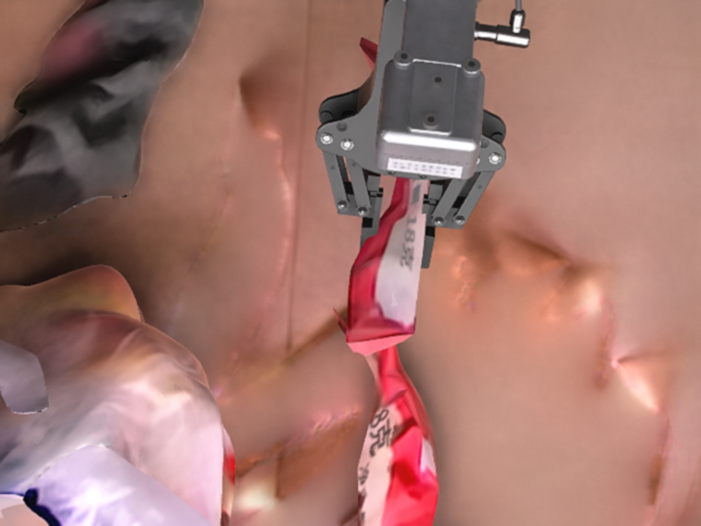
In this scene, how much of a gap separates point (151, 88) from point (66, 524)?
0.299 meters

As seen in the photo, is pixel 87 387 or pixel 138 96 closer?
pixel 87 387

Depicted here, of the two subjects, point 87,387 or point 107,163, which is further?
point 107,163

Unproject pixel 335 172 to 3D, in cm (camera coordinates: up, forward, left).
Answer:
(4.3, 125.2, 0.7)

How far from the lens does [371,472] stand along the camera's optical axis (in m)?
1.325

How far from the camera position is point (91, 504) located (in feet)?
3.919

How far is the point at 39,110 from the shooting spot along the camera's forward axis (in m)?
1.382

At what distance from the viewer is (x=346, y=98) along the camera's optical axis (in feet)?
4.096

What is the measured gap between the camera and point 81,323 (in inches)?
49.87

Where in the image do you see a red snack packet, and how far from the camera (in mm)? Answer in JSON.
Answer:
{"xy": [393, 438], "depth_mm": 1323}

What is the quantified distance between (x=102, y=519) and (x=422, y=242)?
8.04 inches

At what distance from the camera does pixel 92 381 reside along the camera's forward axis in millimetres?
1226

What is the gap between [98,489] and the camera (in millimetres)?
1197

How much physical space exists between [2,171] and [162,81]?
98 mm

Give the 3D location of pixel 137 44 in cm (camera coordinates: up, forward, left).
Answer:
(11.7, 140.5, 11.4)

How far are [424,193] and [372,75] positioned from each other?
6.7cm

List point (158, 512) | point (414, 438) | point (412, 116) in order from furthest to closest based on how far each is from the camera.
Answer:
point (414, 438)
point (158, 512)
point (412, 116)

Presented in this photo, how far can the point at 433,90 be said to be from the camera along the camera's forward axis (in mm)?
1095
